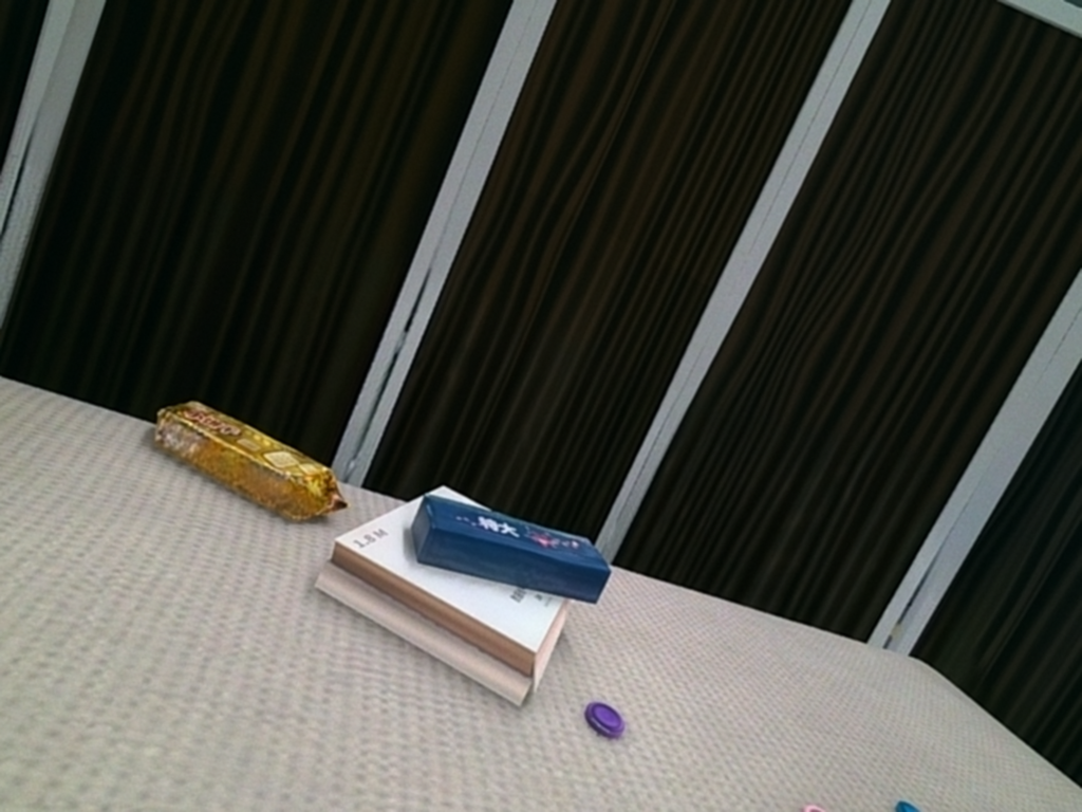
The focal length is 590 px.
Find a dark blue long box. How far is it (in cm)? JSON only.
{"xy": [502, 537], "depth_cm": 47.5}
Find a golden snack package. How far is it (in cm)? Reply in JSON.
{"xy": [315, 490], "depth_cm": 51.9}
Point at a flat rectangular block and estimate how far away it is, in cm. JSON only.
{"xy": [446, 603], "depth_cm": 41.4}
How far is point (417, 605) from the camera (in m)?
0.42
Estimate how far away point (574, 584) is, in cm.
49.5
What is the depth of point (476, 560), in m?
0.46
